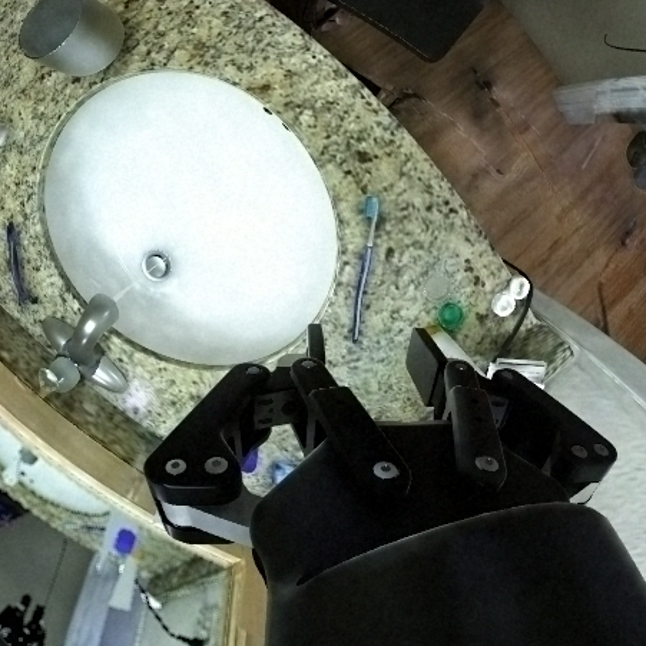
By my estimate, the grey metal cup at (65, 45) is 18 centimetres from the camera.
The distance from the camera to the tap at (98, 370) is 43 centimetres.
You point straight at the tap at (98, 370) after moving 32 centimetres to the left and 15 centimetres down.
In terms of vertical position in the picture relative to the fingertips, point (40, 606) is further down.
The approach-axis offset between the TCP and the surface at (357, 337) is 24 centimetres.
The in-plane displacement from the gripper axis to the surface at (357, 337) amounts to 4 centimetres to the right and 11 centimetres down.
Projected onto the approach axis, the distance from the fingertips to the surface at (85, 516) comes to 6 centimetres.
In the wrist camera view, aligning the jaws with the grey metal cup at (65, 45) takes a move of 24 centimetres to the left and 24 centimetres up.
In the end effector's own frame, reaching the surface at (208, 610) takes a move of 16 centimetres to the left, 41 centimetres down and 2 centimetres forward.
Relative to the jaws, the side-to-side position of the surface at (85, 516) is 31 centimetres to the left.
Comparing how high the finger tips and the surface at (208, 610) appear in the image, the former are higher.
